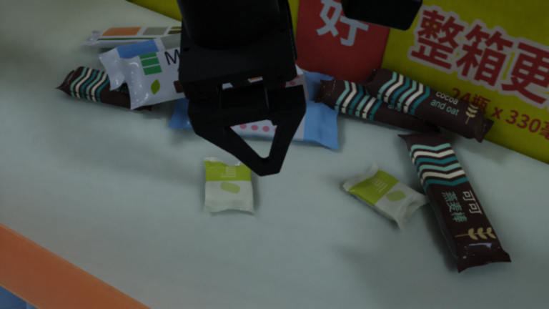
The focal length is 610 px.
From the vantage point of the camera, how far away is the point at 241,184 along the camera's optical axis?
0.469 m

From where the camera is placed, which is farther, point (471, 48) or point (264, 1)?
point (471, 48)

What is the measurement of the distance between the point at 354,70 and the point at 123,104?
8.37 inches

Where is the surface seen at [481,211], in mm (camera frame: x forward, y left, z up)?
(456, -156, -43)

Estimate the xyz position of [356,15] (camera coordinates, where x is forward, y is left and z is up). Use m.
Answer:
(0.344, -0.046, 0.079)

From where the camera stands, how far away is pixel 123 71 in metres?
0.507

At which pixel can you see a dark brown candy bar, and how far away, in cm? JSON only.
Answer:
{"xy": [463, 215], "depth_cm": 45.2}

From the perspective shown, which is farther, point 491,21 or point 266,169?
point 491,21

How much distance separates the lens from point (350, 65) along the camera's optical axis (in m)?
0.564

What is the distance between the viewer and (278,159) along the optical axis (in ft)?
1.299

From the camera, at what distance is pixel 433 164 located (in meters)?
0.488

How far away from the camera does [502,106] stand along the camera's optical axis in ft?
1.680

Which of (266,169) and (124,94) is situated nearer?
(266,169)

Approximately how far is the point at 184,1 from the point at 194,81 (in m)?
0.044

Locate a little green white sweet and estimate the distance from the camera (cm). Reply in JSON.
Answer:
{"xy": [229, 177], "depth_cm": 47.3}

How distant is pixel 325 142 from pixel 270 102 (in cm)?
17.0

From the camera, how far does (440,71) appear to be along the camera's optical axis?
0.521m

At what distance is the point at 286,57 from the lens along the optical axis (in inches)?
12.99

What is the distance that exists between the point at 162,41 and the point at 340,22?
160 millimetres
